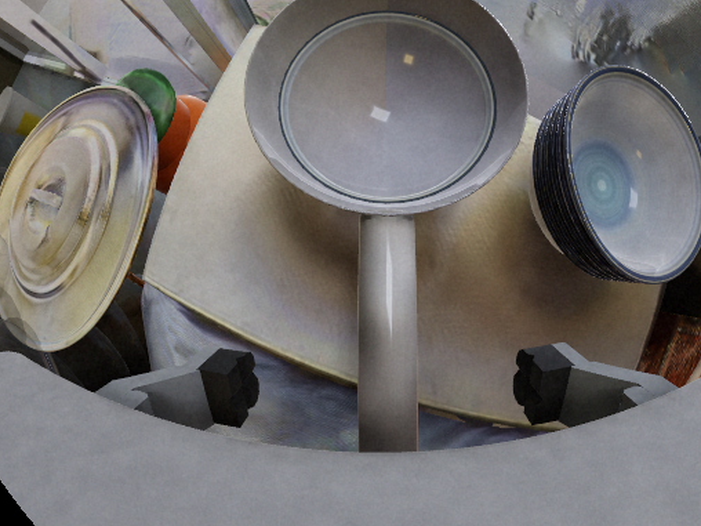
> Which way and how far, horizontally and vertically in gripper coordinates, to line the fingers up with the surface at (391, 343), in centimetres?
0.3 cm right; 2.7 cm down
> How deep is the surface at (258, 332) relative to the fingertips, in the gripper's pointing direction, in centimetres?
22.0 cm
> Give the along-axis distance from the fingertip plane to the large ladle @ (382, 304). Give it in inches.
3.6 in
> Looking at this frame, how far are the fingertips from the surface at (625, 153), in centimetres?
33.2 cm
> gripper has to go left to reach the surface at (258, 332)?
yes
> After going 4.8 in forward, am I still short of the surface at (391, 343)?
no
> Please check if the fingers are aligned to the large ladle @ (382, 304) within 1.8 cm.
yes
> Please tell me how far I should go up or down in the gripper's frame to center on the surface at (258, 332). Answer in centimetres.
8.6 cm down
